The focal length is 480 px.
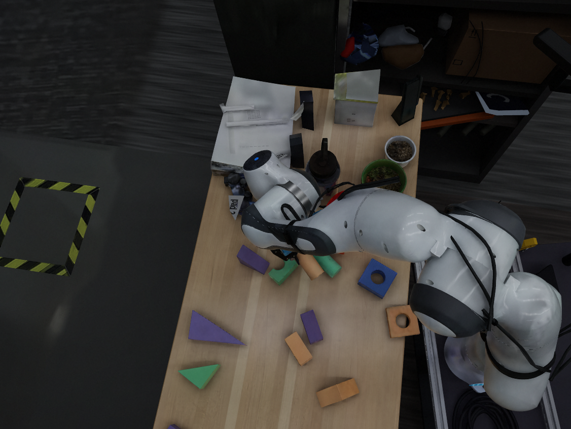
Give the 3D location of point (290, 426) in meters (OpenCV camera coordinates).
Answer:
(0.013, 0.523, 1.201)

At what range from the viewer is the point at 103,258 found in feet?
8.09

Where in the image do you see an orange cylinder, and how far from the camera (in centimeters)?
[310, 265], 123.0 centimeters

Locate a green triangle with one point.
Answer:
(201, 372)

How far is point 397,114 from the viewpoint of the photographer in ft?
4.72

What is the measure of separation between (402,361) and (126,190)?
1855 millimetres

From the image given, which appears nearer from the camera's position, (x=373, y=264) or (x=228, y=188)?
(x=373, y=264)

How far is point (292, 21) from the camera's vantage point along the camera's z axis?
5.214 ft

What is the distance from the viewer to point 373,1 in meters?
1.51

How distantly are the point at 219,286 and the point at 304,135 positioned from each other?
517mm

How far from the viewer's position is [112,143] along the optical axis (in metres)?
2.70

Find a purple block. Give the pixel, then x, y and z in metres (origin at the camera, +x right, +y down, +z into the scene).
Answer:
(315, 334), at (0.077, 0.304, 1.234)

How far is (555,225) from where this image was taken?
241.9 centimetres

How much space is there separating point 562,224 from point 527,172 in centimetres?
30.7

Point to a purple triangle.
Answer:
(201, 329)

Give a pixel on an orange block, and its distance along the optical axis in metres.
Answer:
[405,311], 1.262 metres

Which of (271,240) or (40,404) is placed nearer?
(271,240)

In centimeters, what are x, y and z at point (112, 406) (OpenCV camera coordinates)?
(-79.2, 87.8, 221.1)

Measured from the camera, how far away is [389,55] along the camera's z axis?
5.639 ft

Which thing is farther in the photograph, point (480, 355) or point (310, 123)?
point (310, 123)

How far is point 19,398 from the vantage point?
2241 mm

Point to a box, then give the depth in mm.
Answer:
(358, 109), 1384 mm

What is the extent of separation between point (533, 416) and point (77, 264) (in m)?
2.10
